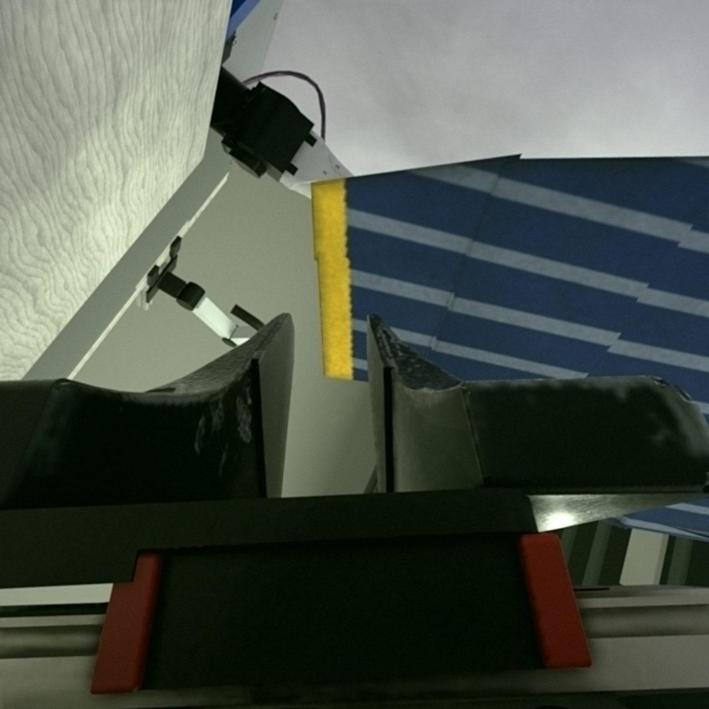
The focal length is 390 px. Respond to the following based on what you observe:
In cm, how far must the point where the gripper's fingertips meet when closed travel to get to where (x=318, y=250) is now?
4.2

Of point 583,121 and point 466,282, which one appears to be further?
point 583,121

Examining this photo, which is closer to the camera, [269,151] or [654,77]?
[269,151]

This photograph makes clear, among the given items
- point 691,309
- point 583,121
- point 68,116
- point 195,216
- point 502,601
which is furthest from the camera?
point 195,216

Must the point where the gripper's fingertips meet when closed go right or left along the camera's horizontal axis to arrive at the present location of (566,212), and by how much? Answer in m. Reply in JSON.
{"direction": "right", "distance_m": 0.093}

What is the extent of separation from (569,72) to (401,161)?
31.6 cm

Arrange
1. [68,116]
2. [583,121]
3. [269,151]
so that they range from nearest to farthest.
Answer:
[68,116]
[269,151]
[583,121]

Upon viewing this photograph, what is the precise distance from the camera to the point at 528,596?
2.6 cm

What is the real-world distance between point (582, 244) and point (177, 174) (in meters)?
0.29

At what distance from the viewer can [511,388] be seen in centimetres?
3.3

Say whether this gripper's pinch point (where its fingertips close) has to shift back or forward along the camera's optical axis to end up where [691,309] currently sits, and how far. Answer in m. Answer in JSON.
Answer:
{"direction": "forward", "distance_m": 0.025}

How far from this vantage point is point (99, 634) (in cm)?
3.1

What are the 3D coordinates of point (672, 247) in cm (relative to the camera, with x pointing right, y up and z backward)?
(12.6, 4.2, -15.4)

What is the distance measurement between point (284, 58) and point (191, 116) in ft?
1.89

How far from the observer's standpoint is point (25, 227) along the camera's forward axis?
0.541 feet

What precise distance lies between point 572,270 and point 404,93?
649mm

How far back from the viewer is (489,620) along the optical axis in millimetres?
26

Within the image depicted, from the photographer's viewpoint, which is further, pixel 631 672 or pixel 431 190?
pixel 431 190

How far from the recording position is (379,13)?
0.58 meters

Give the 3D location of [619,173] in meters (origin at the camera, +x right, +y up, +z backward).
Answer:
(0.097, 0.066, -0.141)

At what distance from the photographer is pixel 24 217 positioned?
0.527 feet

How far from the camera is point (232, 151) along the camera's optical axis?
0.45m

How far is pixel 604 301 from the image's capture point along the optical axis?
171mm

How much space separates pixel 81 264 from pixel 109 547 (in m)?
0.27

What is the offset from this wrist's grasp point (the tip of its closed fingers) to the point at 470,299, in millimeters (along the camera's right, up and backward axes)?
(64, 10, -36)

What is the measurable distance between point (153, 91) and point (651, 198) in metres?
0.23

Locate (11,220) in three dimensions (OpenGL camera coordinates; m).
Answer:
(-0.136, 0.053, -0.154)
